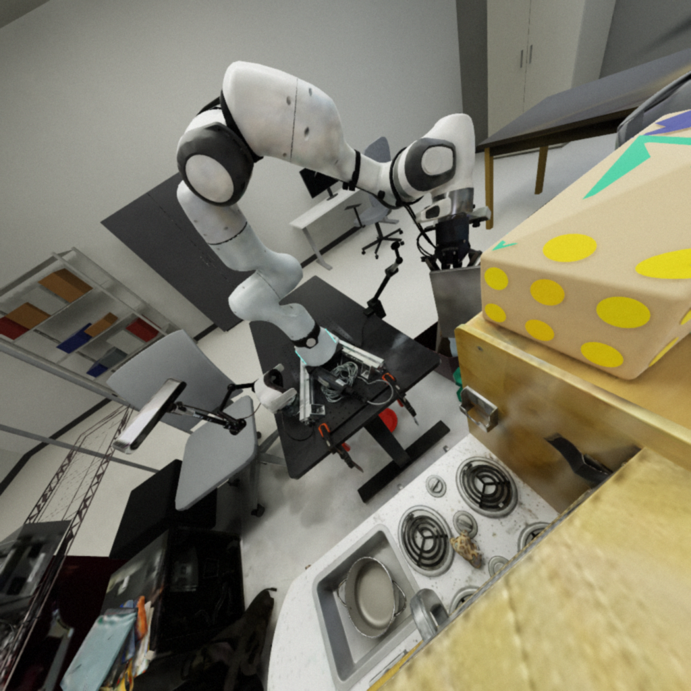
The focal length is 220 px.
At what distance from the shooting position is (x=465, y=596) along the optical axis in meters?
0.459

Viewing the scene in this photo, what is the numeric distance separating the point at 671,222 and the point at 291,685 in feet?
3.216

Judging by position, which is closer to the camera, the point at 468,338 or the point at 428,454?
the point at 468,338

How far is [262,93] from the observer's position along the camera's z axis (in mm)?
328

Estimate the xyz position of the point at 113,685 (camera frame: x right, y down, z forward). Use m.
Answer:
(-0.781, 1.141, 0.737)

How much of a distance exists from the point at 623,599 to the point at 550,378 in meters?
0.185

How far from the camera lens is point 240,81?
1.053ft

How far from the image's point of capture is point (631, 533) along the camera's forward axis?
187mm

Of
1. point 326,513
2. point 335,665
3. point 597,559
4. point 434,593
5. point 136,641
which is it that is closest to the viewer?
point 597,559

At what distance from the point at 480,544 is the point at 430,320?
1.517 meters

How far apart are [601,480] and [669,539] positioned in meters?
0.141

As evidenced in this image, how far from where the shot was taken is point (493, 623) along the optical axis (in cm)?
18.7

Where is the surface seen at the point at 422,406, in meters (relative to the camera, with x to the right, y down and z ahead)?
(0.480, 0.379, 1.361)

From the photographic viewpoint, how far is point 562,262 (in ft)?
0.733

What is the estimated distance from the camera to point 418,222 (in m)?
0.518

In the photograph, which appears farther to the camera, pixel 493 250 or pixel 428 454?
pixel 428 454

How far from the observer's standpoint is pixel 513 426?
1.341 ft
